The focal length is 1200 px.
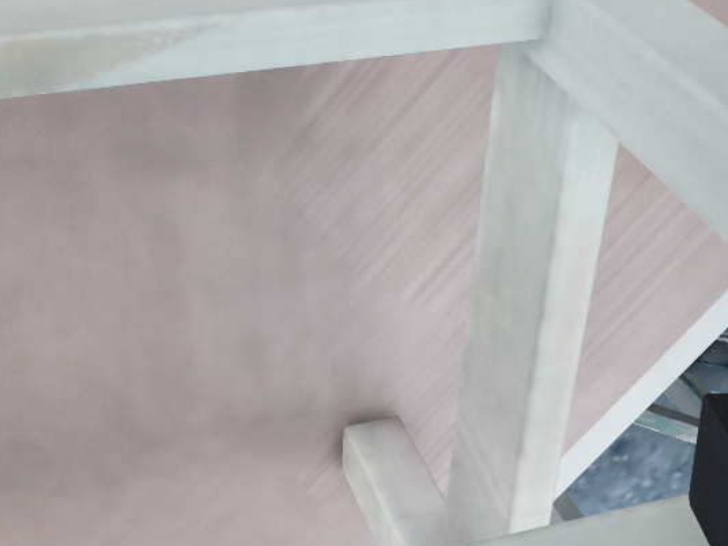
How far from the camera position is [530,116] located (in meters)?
0.370

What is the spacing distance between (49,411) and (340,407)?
140 mm

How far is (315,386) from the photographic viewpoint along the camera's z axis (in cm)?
56.9

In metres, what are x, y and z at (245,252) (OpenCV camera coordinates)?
(-0.051, -0.009, 0.514)

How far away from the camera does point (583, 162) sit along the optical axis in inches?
13.89

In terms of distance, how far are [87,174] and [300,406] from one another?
0.541ft

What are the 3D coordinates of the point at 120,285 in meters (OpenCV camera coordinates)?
(-0.102, 0.005, 0.501)

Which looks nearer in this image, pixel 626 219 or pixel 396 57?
pixel 396 57

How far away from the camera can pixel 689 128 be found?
0.886ft

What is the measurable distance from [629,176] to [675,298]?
88 millimetres

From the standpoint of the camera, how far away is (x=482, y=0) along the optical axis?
0.313 m

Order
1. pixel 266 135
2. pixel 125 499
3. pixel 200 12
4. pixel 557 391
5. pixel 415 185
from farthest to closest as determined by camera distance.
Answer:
pixel 125 499 → pixel 415 185 → pixel 266 135 → pixel 557 391 → pixel 200 12

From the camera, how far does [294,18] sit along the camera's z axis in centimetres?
29.8

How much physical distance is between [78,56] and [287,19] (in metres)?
0.052

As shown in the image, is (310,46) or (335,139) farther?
(335,139)

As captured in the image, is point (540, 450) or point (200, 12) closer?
point (200, 12)

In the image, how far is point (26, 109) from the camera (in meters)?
0.446

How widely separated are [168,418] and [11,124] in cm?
16.5

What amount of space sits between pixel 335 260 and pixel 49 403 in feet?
0.459

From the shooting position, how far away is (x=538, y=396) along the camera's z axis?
1.318 feet

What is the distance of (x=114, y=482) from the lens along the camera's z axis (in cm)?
55.9

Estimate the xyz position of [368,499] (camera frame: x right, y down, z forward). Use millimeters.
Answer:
(2, 106, 567)

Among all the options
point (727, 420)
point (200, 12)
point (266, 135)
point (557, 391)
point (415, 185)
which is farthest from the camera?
point (415, 185)
